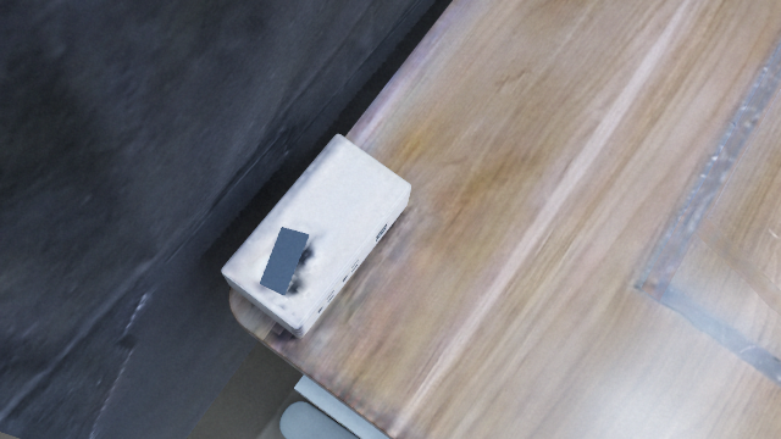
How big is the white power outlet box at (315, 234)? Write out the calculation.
Real span ≈ 14.0 cm
Endpoints: (258, 307), (375, 159)
Apparent span = √((375 - 258)² + (307 - 159)²) = 189 px
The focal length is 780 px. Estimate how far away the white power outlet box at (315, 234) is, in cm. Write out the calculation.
Depth = focal length × real span / apparent span = 780 × 14.0 / 189 = 57.8 cm
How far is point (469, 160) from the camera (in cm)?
64.5
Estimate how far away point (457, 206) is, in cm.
63.2
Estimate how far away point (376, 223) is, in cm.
57.3
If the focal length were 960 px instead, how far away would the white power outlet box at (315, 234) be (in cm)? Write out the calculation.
Depth = focal length × real span / apparent span = 960 × 14.0 / 189 = 71.1 cm
